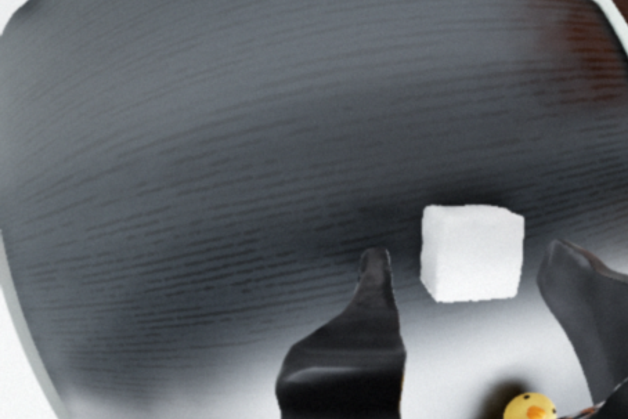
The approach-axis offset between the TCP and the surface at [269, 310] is 0.8 cm.
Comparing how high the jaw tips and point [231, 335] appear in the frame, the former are higher.
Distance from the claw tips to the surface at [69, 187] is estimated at 20.0 cm.
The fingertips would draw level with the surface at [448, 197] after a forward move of 2.3 cm.
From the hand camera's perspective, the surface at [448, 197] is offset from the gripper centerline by 2.0 cm up.
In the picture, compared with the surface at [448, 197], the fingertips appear lower.
